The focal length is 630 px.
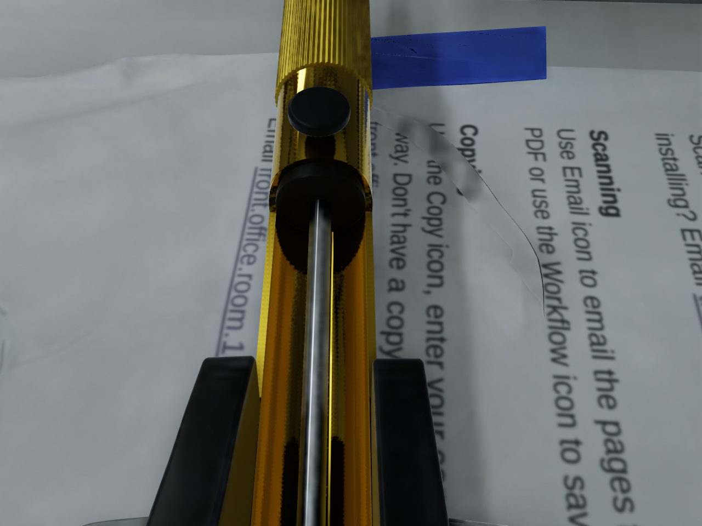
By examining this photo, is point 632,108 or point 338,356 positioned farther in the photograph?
point 632,108

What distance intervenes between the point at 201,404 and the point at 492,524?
0.037m

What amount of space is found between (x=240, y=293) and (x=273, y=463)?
0.190 ft

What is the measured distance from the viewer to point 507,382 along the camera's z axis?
13.2cm

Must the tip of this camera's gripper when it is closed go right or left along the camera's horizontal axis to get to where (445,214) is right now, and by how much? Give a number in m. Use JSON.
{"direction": "right", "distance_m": 0.029}

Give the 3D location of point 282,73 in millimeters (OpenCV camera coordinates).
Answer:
(-14, -38, 125)

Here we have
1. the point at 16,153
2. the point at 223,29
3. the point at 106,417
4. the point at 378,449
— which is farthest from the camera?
the point at 223,29

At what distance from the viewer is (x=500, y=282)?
0.144 metres

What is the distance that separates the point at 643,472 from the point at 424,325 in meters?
0.051

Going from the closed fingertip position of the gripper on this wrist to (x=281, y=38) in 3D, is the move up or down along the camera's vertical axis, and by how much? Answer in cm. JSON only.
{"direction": "up", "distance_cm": 7.0}

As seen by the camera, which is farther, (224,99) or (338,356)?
(224,99)

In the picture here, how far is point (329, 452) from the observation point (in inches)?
3.77

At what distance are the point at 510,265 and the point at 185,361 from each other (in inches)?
3.00

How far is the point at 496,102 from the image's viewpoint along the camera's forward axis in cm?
18.0

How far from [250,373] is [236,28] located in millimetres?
148

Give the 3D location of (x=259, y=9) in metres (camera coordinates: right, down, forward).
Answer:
(-0.030, -0.083, 0.206)

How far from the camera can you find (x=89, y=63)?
0.630 ft

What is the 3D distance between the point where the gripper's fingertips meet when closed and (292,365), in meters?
0.012

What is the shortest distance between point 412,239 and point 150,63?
0.324 ft

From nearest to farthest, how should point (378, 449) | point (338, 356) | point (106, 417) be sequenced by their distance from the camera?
point (378, 449)
point (338, 356)
point (106, 417)

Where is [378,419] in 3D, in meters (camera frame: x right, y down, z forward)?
(0.003, 0.019, 0.077)

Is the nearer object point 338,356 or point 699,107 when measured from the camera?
point 338,356

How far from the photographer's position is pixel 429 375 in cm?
13.4

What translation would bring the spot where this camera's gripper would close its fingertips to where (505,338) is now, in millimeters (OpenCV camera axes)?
(39, -5, 44)

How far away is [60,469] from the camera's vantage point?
12.4 centimetres

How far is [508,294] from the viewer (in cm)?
14.2

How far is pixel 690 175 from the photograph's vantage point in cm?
16.3
